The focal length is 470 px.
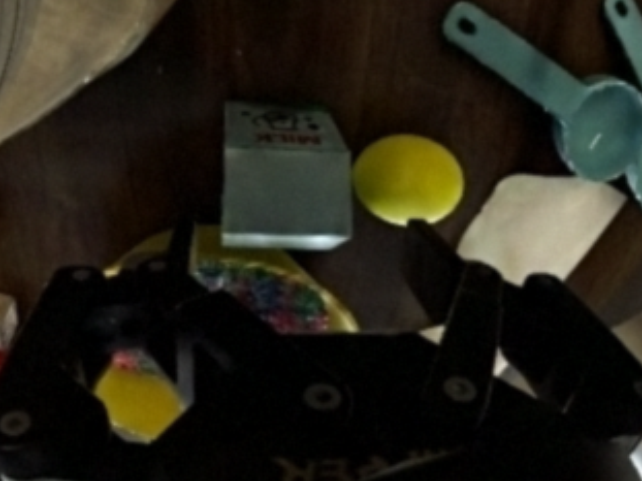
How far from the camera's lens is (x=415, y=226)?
0.527 feet

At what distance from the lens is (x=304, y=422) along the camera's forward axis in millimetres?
69

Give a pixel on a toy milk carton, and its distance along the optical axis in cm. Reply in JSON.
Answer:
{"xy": [273, 149], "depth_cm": 18.0}

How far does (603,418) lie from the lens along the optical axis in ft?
0.277

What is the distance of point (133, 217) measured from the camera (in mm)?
252

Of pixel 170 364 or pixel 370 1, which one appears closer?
pixel 170 364

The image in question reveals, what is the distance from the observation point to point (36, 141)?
0.212 m

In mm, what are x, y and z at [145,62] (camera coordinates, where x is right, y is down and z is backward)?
(-82, -85, -200)

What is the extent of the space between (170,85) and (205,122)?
26 mm

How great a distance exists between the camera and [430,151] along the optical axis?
219mm

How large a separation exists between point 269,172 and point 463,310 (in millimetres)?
103

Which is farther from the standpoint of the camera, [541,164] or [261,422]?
[541,164]

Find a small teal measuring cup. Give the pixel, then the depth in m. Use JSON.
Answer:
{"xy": [603, 124], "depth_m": 0.254}

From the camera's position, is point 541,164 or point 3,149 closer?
point 3,149

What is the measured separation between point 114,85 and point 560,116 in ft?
0.757

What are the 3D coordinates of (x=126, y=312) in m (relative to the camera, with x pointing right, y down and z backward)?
(-0.046, 0.018, -0.103)

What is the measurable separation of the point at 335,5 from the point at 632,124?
0.192 metres

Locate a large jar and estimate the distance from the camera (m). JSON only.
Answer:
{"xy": [25, 65], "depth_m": 0.077}

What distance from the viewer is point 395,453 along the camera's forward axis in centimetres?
7.1

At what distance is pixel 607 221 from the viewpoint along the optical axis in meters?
0.314
